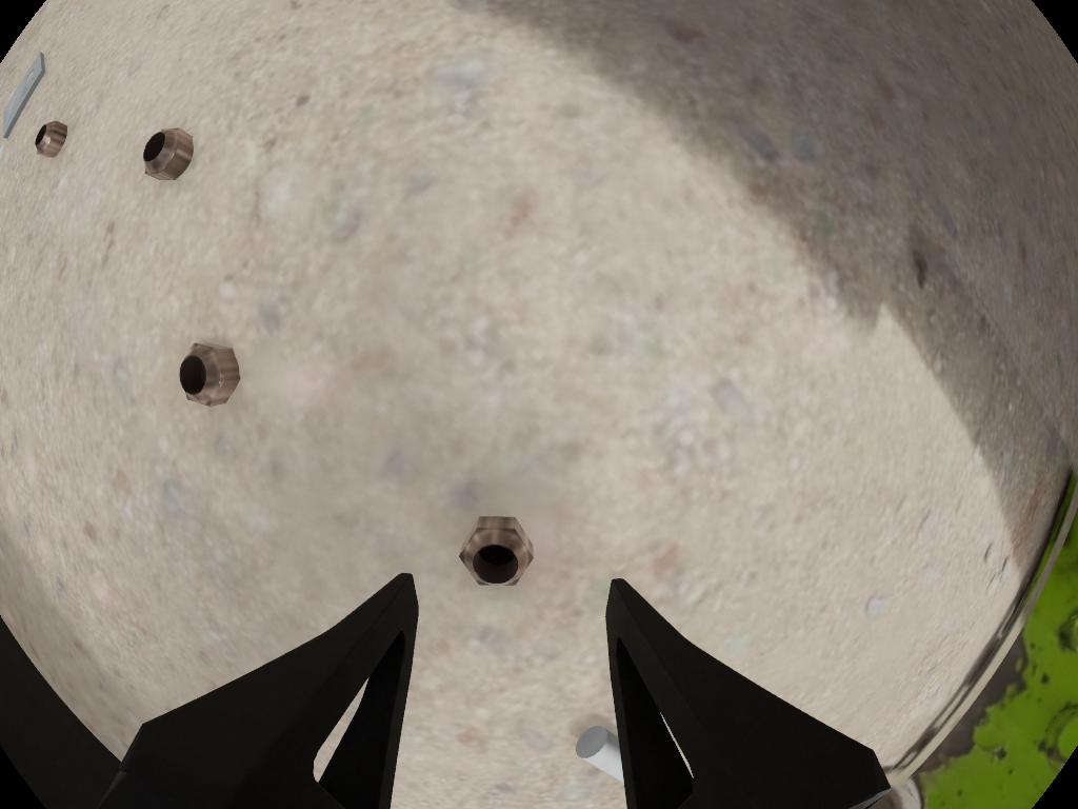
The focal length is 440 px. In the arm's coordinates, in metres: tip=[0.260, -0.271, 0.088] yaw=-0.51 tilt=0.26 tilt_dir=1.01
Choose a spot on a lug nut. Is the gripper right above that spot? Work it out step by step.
Lug nut: pixel (212, 383)
Spot straight below the gripper: (513, 550)
Offset right in the image ~ -0.096 m
Offset up in the image ~ 0.051 m
Image right, in the arm's axes = (cos(yaw), sin(yaw)) = (cos(-0.51), sin(-0.51)) = (0.873, -0.488)
Image up, in the arm's axes = (-sin(yaw), cos(yaw)) = (0.488, 0.873)
Move = offset right * image right + offset up * image up = -0.096 * (0.873, -0.488) + 0.051 * (0.488, 0.873) = (-0.059, 0.091) m
Goal = tip + move = (0.260, -0.271) + (-0.059, 0.091) = (0.201, -0.180) m
Distance to move = sqrt((-0.059)**2 + 0.091**2) = 0.108 m
Lined up (within 0.02 m)? 0.108 >= 0.02, so no
